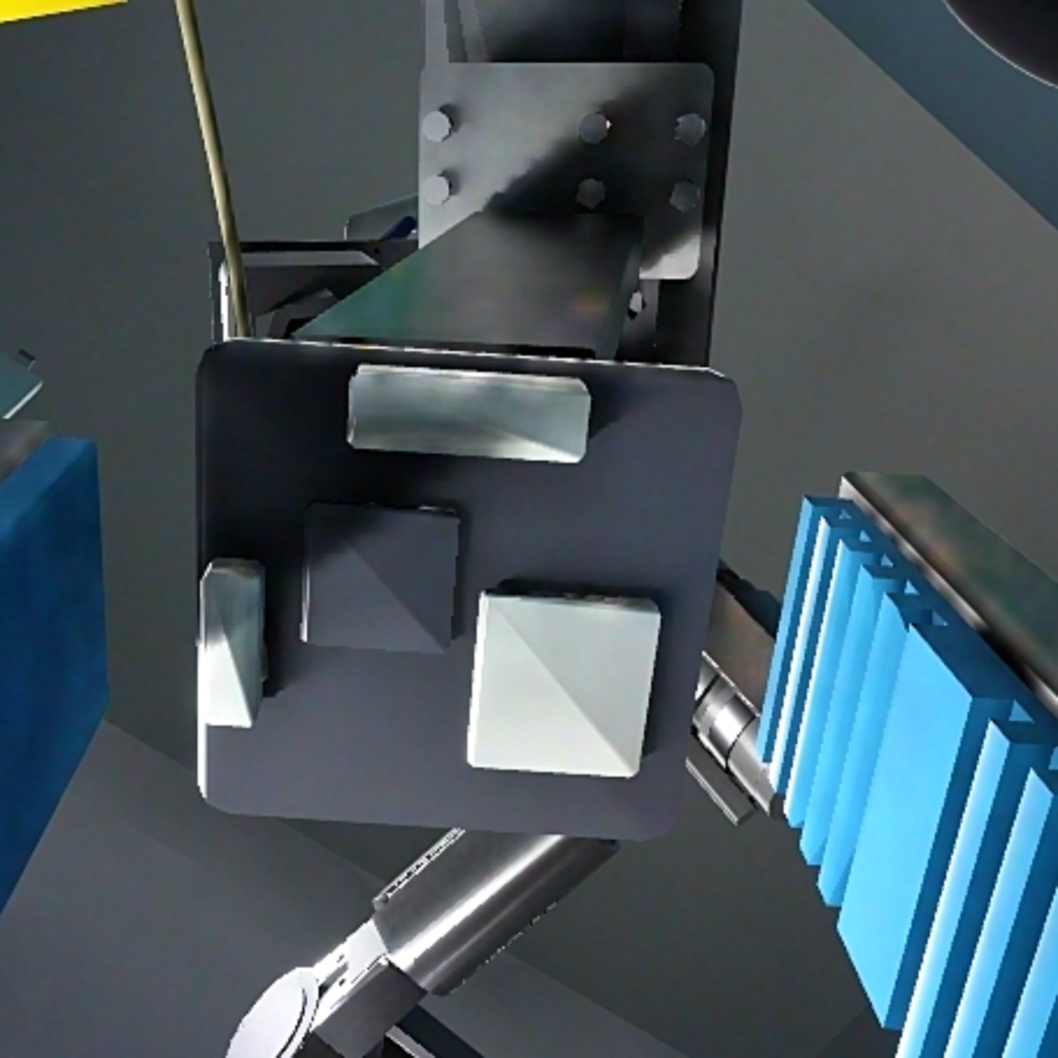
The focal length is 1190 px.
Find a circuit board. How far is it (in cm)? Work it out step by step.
Location: (384, 549)
Opposite edges: (195, 426), (741, 411)
Size in pixels = √((741 - 195)² + (426 - 411)²) = 546 px
Actual size ≈ 3.8 cm
Distance = focal length × actual size / size in pixels = 1190 × 3.8 / 546 = 8.3 cm
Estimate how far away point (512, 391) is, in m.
0.08
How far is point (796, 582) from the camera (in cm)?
8.2
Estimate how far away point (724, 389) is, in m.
0.08
